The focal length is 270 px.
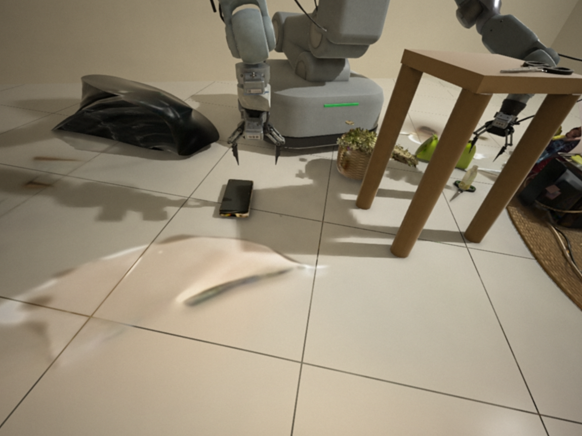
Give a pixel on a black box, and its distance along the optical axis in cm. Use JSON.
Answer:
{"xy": [556, 205], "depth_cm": 89.1}

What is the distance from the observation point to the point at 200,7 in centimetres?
166.2

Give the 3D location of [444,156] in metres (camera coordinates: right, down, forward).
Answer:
(0.320, -0.129, 0.566)

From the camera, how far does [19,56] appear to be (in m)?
1.488

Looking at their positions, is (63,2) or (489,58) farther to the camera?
(63,2)

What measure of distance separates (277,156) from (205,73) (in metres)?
1.500

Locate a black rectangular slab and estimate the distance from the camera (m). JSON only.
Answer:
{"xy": [232, 204], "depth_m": 0.830}

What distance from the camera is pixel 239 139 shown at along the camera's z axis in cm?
69.2

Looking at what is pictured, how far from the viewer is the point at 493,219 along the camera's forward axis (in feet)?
2.491

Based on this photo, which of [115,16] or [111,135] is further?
[115,16]

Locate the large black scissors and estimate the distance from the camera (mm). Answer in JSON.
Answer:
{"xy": [538, 67], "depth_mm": 567}

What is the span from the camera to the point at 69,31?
4.935 feet

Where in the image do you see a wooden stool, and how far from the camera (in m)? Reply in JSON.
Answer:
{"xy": [476, 92], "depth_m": 0.487}

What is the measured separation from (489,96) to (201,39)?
1810 millimetres

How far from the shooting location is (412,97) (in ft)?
2.237

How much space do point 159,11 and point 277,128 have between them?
120.1 centimetres

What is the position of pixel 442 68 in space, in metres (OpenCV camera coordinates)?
(0.303, -0.301, 0.549)

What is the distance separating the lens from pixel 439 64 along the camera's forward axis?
556 millimetres

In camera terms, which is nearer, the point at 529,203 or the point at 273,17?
the point at 529,203

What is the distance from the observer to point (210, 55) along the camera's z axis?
1.829 m

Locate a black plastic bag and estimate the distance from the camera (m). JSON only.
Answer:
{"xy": [123, 110], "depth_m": 0.988}

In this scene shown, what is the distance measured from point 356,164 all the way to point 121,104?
839 millimetres
